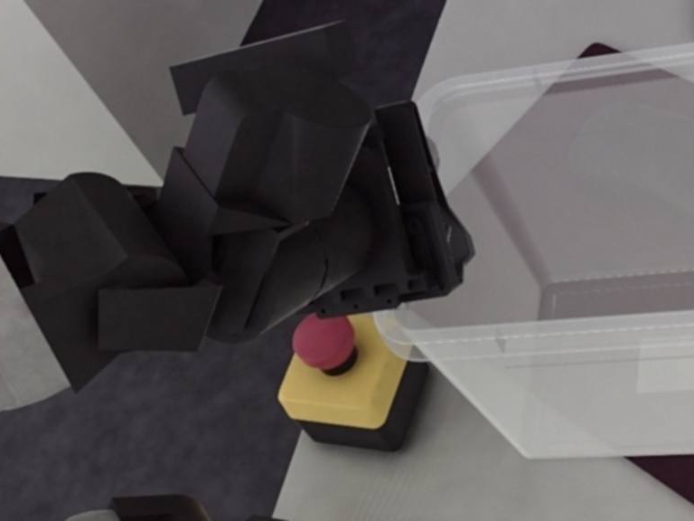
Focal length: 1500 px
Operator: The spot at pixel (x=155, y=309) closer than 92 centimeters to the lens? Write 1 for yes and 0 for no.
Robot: 1
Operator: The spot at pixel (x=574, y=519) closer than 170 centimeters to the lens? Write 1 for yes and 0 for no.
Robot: 1
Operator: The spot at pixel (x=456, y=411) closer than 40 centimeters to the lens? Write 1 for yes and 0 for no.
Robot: 0
